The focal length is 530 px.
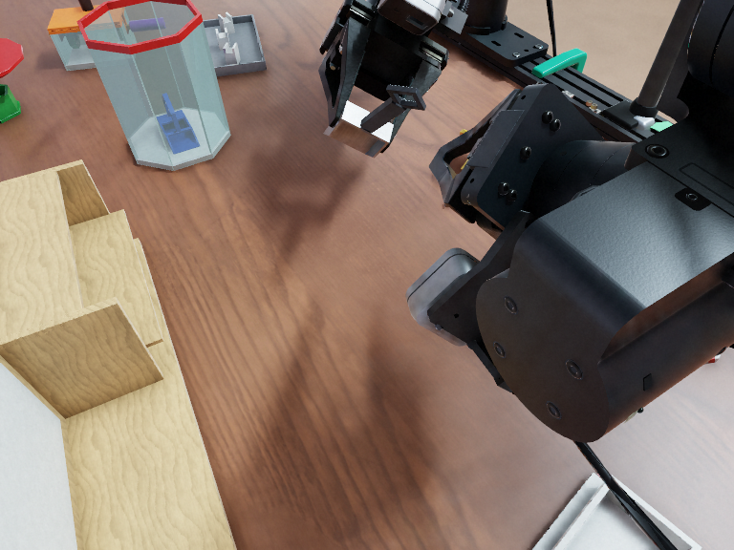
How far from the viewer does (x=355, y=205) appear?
1.748 feet

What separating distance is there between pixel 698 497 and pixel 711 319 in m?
0.266

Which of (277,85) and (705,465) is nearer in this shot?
(705,465)

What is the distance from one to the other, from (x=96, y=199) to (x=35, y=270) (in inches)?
4.53

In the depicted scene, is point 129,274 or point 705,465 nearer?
point 705,465

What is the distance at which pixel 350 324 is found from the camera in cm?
43.9

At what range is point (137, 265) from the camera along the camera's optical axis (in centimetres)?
41.7

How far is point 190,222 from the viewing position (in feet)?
1.708

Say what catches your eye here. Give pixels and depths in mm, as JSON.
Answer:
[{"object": "scoop", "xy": [358, 132], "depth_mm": 457}, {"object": "tall jar", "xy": [170, 86], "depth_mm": 507}]

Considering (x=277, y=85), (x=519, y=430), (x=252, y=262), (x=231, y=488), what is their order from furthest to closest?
1. (x=277, y=85)
2. (x=252, y=262)
3. (x=519, y=430)
4. (x=231, y=488)

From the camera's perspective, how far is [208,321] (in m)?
0.443

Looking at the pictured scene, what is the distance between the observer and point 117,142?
0.607 m

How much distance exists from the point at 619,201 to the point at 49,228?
366 millimetres

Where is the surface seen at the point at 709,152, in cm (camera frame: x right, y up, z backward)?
(10.0, 3.6, -15.5)

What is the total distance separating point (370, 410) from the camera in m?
0.389

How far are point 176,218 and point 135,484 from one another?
0.871ft

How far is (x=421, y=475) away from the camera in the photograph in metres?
0.358

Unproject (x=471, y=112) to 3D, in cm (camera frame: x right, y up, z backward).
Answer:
(12.6, 19.6, -63.8)
